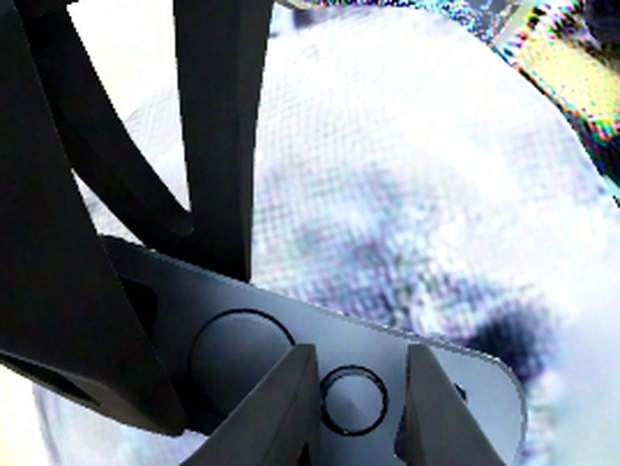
- Between pixel (x=330, y=427) and pixel (x=91, y=416), which is further from where the shot was taken?
Options: pixel (x=91, y=416) | pixel (x=330, y=427)
- pixel (x=91, y=416)
- whether pixel (x=563, y=250) is farther from the viewer than pixel (x=210, y=409)
Options: No | Yes
- Yes
- From the camera's point of view, is pixel (x=79, y=137) or pixel (x=443, y=181) farther away?
Options: pixel (x=443, y=181) | pixel (x=79, y=137)
- pixel (x=443, y=181)
- the depth at pixel (x=568, y=291)?
Options: 27.4 cm | 7.5 cm | 14.3 cm | 3.9 cm
- 14.3 cm
- I'm wondering how far pixel (x=443, y=181) is from pixel (x=79, y=137).
Options: 10.0 cm | 7.1 cm
- 10.0 cm
